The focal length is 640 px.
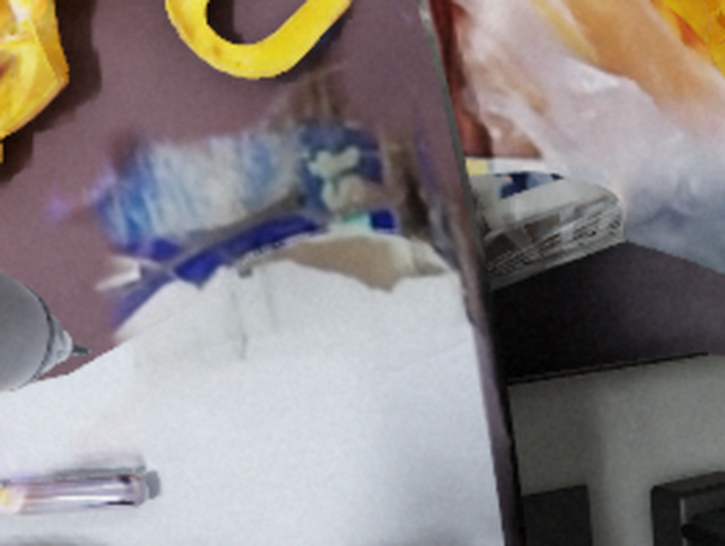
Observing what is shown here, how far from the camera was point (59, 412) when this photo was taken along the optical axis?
0.24 metres

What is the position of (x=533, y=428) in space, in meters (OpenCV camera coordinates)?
(0.218, 0.189, 0.775)

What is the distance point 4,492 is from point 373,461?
0.15 meters

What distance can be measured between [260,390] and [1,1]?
21.9 cm

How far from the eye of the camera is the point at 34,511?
219 millimetres

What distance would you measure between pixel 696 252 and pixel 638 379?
50.6cm

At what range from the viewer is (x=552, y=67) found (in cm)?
31.8

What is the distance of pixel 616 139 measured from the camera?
0.33 m

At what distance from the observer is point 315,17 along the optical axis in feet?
0.90

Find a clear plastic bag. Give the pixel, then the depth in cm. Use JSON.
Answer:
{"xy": [560, 28], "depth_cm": 32.5}

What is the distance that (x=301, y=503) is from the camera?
0.778ft

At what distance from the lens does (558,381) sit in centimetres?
81.3

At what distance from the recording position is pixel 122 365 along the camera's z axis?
245 millimetres

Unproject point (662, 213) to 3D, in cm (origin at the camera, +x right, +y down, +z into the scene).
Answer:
(17.8, -4.2, 35.8)
